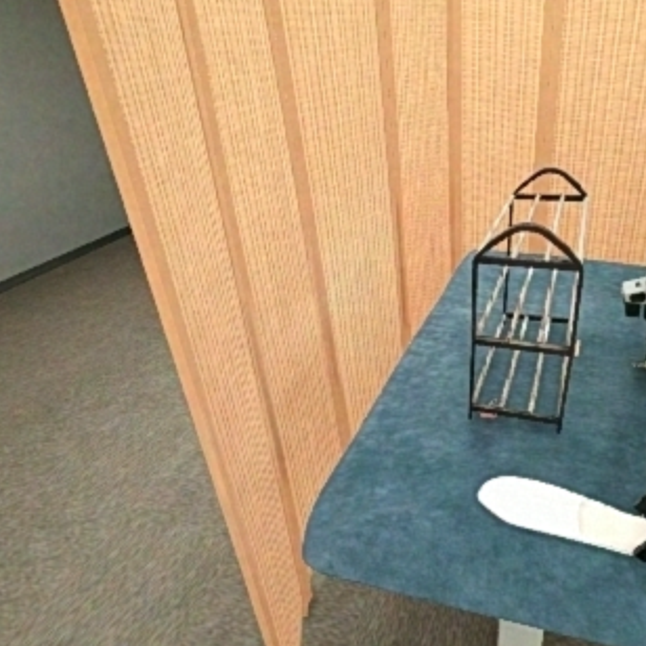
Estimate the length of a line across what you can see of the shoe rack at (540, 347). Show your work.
Actual span ≈ 18.8 cm
Edge pixels: (472, 295), (580, 302)
Apparent span = √((580 − 472)² + (302 − 295)²) = 108 px
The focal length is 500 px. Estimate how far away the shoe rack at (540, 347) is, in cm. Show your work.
Depth = focal length × actual span / apparent span = 500 × 18.8 / 108 = 87.0 cm
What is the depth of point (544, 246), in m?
2.121
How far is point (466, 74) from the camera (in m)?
1.803
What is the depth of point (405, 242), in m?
1.840
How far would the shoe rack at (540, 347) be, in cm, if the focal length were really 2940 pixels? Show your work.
Depth = focal length × actual span / apparent span = 2940 × 18.8 / 108 = 511.8 cm
